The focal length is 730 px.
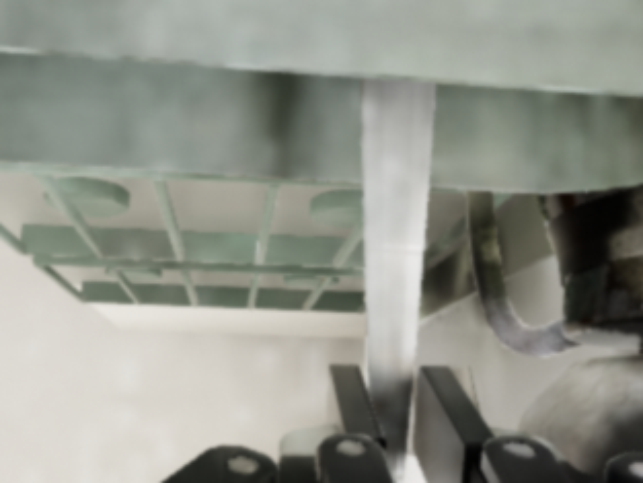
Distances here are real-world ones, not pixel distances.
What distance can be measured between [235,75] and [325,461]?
13.2cm

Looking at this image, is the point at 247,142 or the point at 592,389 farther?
the point at 592,389

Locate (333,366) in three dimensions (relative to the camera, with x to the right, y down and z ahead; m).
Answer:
(0.003, 0.028, 0.164)

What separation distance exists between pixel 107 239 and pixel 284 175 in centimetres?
67.4

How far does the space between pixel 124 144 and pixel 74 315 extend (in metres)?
1.810

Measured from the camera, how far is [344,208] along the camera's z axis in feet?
2.305

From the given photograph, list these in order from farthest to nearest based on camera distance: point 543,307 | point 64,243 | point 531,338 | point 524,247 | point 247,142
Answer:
point 64,243 > point 524,247 > point 543,307 > point 531,338 > point 247,142

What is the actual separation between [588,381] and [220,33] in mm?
169

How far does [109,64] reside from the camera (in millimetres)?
211

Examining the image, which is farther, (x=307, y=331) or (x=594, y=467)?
(x=307, y=331)

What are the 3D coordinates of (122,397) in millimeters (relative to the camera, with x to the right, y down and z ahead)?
(-518, 406, 1866)

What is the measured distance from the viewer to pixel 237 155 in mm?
213

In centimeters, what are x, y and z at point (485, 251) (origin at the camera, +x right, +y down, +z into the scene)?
(7.9, 0.5, 36.4)

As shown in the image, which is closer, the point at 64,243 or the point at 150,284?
the point at 64,243

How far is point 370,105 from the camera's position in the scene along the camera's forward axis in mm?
178

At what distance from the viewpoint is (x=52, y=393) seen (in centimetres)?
184.6

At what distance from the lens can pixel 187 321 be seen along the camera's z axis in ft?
5.644

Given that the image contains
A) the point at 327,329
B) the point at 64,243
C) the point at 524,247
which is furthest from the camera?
the point at 327,329

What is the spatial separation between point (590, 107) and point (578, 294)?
7.3cm

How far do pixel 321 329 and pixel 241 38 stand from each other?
1687mm

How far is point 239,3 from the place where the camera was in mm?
151

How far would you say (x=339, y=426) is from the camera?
141 millimetres

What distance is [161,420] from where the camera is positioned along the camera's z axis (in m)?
1.866
